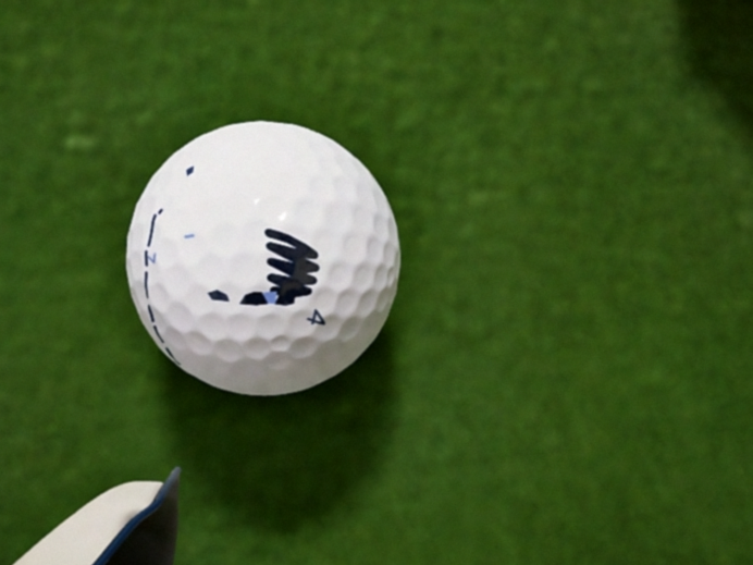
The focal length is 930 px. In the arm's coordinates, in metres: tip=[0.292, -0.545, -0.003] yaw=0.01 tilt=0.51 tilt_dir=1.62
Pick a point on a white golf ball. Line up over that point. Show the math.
White golf ball: at (251, 215)
Where the gripper would land: (326, 450)
Error right in the image: about -0.010 m
Error up in the image: about 0.036 m
Image right, in the arm's axes = (cos(yaw), sin(yaw)) = (cos(0.01), sin(0.01)) = (1.000, 0.010)
Image up, in the arm's axes = (-sin(yaw), cos(yaw)) = (-0.010, 1.000)
Move = error right * image right + error up * image up = -0.010 * (1.000, 0.010) + 0.036 * (-0.010, 1.000) = (-0.010, 0.036) m
Target = tip + move = (0.292, -0.545) + (-0.010, 0.036) = (0.282, -0.509) m
Length of the move = sqrt((-0.010)^2 + 0.036^2) = 0.037 m
Lined up to begin with (within 0.02 m)? 0.037 >= 0.02, so no
